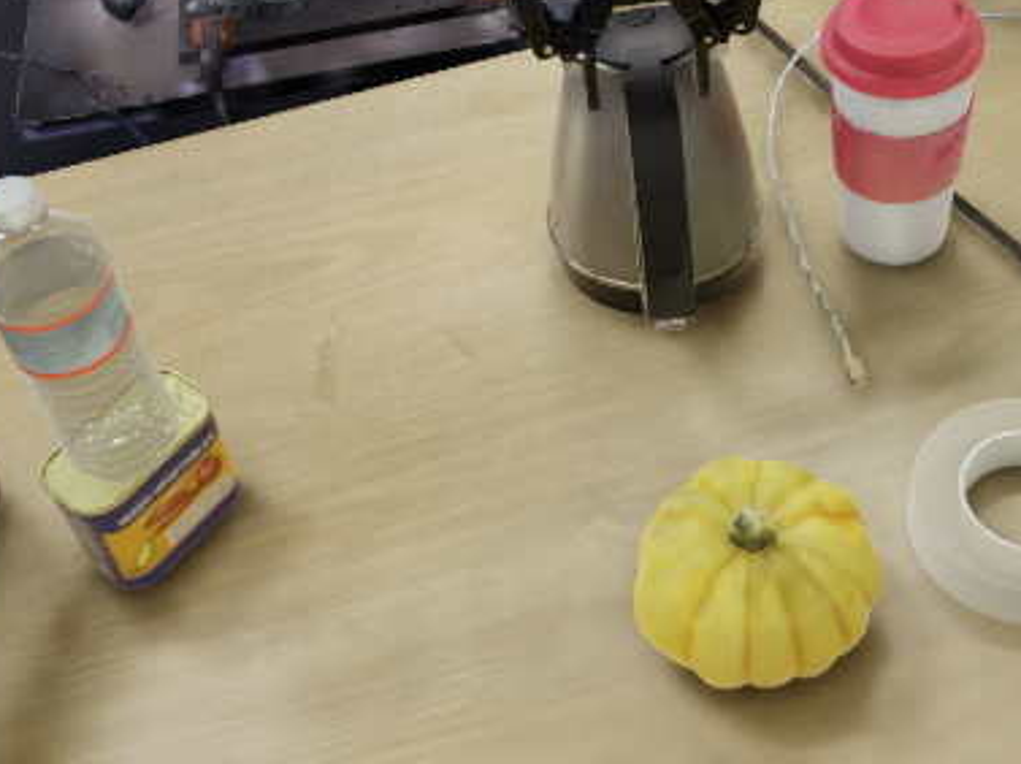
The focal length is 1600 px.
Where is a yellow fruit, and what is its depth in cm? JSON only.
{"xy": [737, 608], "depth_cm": 80.1}
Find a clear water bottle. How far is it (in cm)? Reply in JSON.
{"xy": [96, 367], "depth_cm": 80.5}
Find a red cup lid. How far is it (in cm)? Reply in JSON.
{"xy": [876, 44], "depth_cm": 91.6}
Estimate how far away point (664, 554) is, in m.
0.829
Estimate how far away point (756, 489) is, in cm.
84.7
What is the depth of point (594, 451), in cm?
95.8
